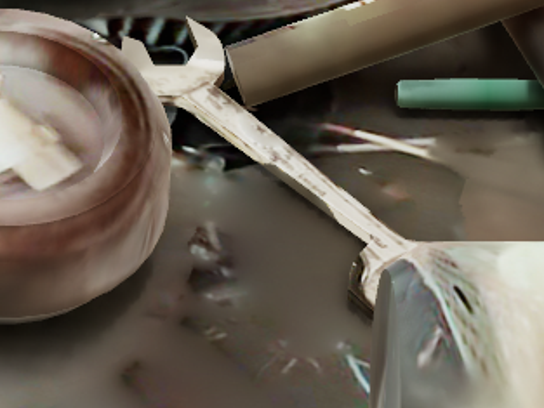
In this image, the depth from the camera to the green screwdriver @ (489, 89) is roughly 1.5 m.
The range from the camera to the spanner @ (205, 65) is 1.5 m.
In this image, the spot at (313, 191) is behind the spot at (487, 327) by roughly 0.3 m.
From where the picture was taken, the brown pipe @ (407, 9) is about 1.4 m away.
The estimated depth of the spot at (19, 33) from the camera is 1.4 m.
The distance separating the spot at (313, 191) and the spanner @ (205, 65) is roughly 0.1 m.
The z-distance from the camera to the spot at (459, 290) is 1.1 m.
